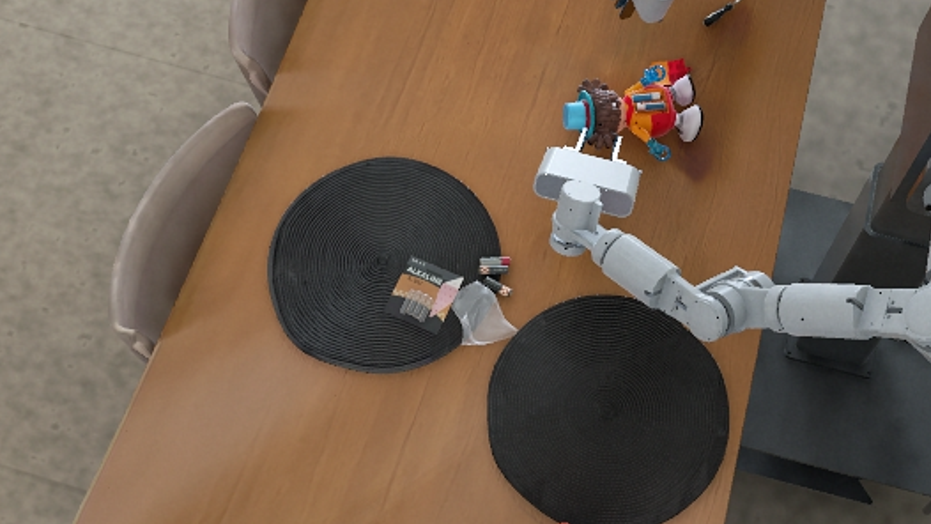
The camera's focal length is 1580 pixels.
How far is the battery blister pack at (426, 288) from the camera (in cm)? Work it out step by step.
True size ≈ 10.5 cm
Opposite edges: (410, 322), (437, 266)
Size in the image = √((437 - 410)² + (322 - 266)²) = 62 px
Distance = focal length × true size / size in the image = 1580 × 10.5 / 62 = 267.6 cm
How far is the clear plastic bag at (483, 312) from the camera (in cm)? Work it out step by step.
True size ≈ 10.9 cm
Opposite edges: (474, 281), (492, 343)
Size in the image = √((492 - 474)² + (343 - 281)²) = 65 px
Distance = focal length × true size / size in the image = 1580 × 10.9 / 65 = 265.0 cm
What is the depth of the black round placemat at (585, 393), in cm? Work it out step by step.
True size ≈ 39.1 cm
Opposite edges: (520, 328), (693, 501)
Size in the image = √((693 - 520)² + (501 - 328)²) = 245 px
Distance = focal length × true size / size in the image = 1580 × 39.1 / 245 = 252.2 cm
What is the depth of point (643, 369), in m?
2.578
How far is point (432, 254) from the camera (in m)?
2.663
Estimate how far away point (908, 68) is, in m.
3.776
